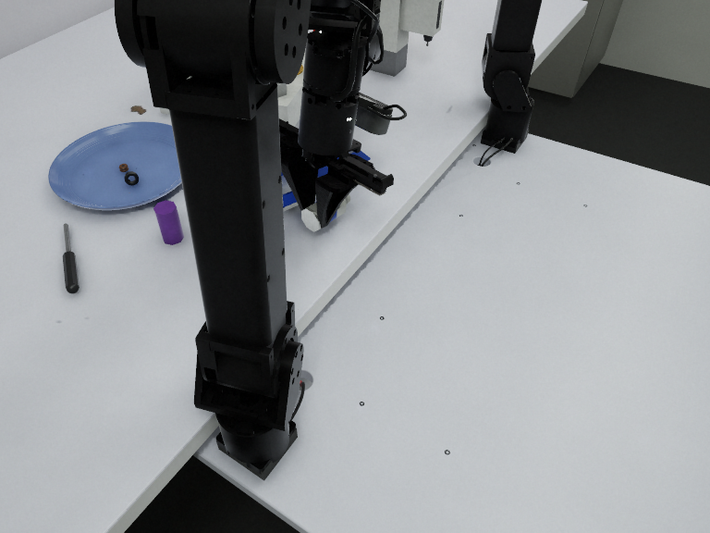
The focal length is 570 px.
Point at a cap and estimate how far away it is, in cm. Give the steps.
Pixel: (165, 214)
Endpoints: (162, 200), (175, 244)
Size in the image = √((175 − 162)² + (244 − 200)²) = 46 px
True size ≈ 5.3 cm
Distance from the camera = focal length × true size ÷ size in the image = 570 × 5.3 ÷ 46 = 65.7 cm
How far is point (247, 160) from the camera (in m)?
0.321
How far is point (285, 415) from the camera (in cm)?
45.5
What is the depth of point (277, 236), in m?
0.389
